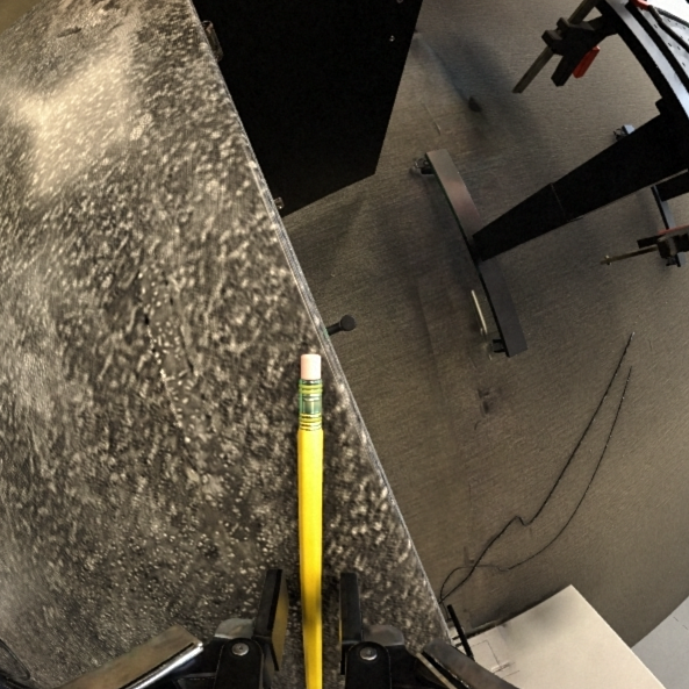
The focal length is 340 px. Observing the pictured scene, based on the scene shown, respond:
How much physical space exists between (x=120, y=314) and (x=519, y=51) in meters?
1.710

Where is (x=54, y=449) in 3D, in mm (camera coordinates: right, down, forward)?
(-129, 46, 109)

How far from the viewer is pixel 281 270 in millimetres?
110

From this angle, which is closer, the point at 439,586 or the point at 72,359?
the point at 72,359

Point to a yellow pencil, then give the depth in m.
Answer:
[309,428], 0.104 m

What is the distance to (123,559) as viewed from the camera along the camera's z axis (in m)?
0.111

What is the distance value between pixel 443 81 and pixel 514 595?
78.78 inches

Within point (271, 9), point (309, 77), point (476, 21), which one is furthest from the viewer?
point (476, 21)

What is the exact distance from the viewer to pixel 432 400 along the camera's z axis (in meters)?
0.981

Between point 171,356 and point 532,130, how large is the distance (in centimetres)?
138.7

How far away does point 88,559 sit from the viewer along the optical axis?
0.111 metres

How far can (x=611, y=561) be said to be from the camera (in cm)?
104.9

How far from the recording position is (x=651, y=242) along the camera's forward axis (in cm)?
29.1

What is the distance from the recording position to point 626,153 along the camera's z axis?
0.993 ft

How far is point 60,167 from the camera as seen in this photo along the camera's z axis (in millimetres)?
104

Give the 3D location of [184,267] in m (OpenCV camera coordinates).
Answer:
(-0.056, -0.027, 0.108)

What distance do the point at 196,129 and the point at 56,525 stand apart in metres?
0.193

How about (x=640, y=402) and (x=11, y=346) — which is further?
(x=640, y=402)
